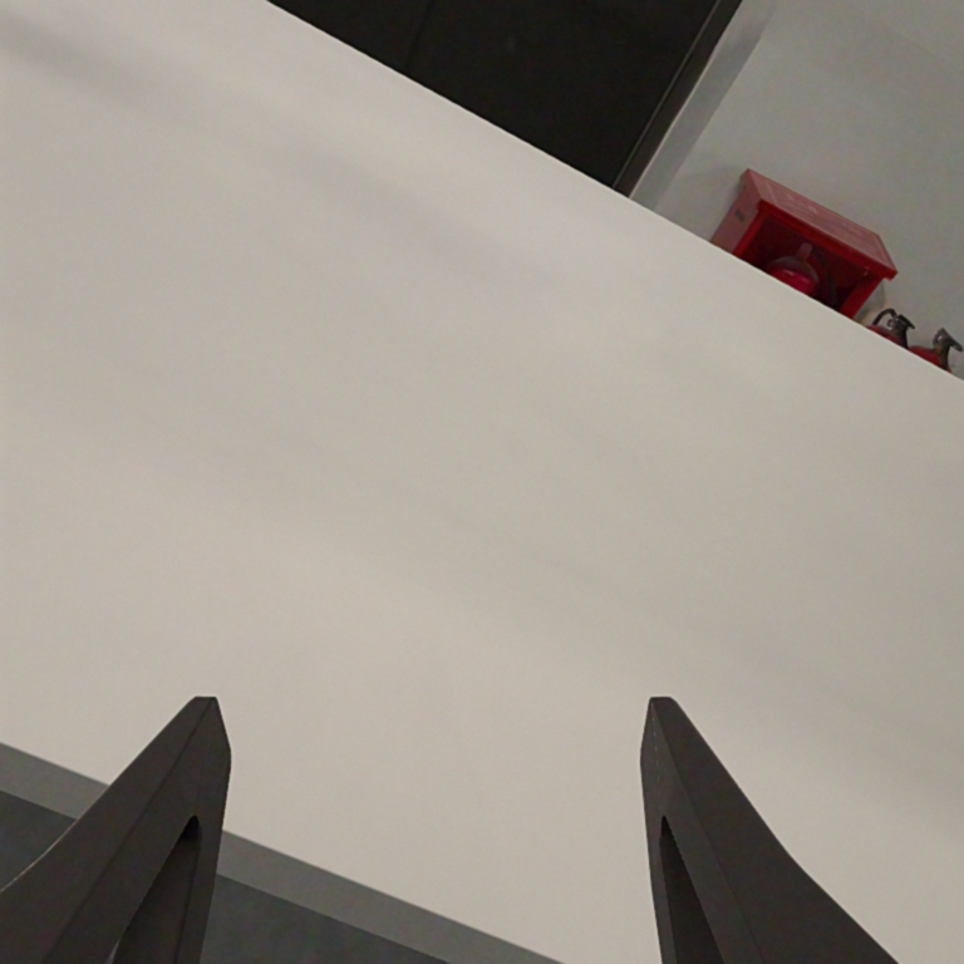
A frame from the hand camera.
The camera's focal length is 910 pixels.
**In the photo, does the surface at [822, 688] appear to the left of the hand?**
No

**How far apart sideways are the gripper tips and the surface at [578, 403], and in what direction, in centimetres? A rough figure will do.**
6 to the right

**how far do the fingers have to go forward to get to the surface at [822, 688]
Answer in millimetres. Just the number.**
213

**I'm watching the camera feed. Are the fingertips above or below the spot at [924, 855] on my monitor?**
Above

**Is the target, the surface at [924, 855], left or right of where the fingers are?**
right

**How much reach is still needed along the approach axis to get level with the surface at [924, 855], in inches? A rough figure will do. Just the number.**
5

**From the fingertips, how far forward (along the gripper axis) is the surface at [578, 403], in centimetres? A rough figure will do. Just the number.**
38

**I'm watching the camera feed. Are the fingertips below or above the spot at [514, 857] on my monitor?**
Above

